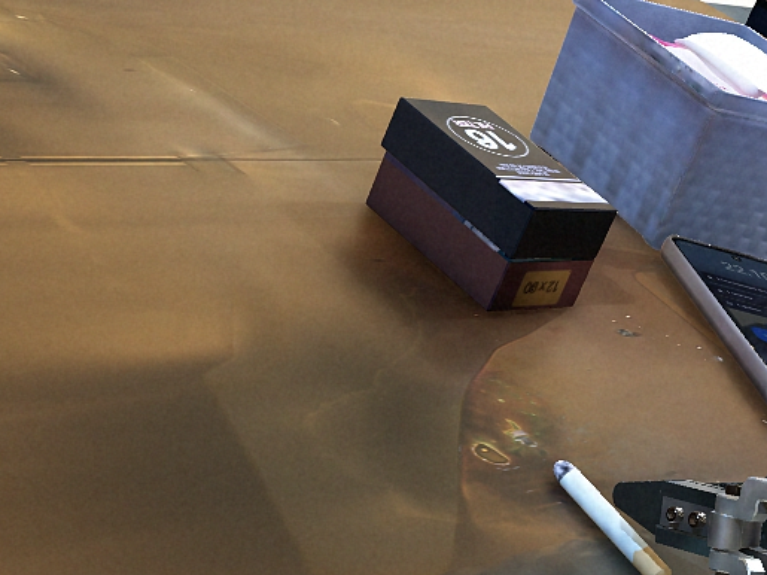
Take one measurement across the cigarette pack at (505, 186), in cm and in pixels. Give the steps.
Physical size ~ 10.9 cm
Edges: (397, 101), (594, 257)
Size in pixels = sqrt((594 - 397)**2 + (257 - 101)**2) = 251 px
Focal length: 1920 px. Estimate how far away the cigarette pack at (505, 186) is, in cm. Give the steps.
Distance from the camera = focal length * physical size / size in pixels = 1920 * 10.9 / 251 = 83.4 cm
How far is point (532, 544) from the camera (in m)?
0.633
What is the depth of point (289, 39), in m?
1.032
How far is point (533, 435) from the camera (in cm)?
70.8
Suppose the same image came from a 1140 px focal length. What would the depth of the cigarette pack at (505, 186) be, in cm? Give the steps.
Distance from the camera = focal length * physical size / size in pixels = 1140 * 10.9 / 251 = 49.5 cm
